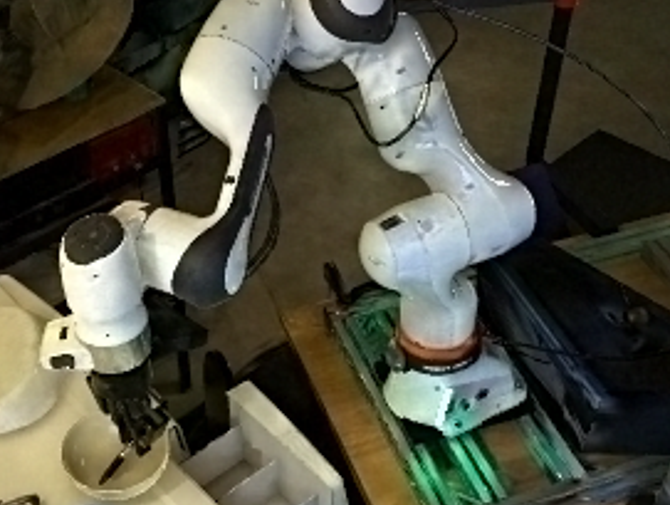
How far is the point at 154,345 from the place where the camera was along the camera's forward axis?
118.4cm

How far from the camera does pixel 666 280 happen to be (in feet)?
6.076

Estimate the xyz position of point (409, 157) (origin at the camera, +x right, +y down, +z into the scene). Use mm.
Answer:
(95, -124, 1326)

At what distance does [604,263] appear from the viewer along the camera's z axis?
6.200 ft

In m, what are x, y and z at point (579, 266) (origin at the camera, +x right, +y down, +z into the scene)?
(0.387, 0.024, 1.618)

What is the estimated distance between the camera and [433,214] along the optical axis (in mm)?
1313

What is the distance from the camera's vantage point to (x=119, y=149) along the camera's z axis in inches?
83.42

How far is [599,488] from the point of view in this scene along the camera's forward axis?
4.814 feet

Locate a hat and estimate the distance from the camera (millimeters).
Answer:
[48, 50], 1999 millimeters

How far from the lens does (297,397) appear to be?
276.6 cm

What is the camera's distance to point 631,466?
149.9cm

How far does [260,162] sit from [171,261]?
163mm
